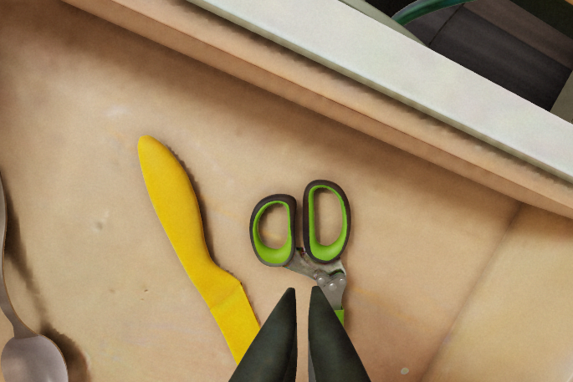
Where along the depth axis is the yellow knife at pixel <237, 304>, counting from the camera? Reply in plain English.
The distance between the lens and the yellow knife at pixel <237, 304> is 24.1cm.
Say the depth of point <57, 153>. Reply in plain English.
From the viewpoint of this photo, point <57, 153> is 20.3cm away.
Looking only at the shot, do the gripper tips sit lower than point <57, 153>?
Yes.
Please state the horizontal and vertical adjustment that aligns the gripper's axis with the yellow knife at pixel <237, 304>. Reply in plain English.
To line the gripper up with the yellow knife at pixel <237, 304> in its own frame, it should move 5.8cm to the left and 9.9cm down.
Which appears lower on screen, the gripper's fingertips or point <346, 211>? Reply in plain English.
The gripper's fingertips are lower in the picture.
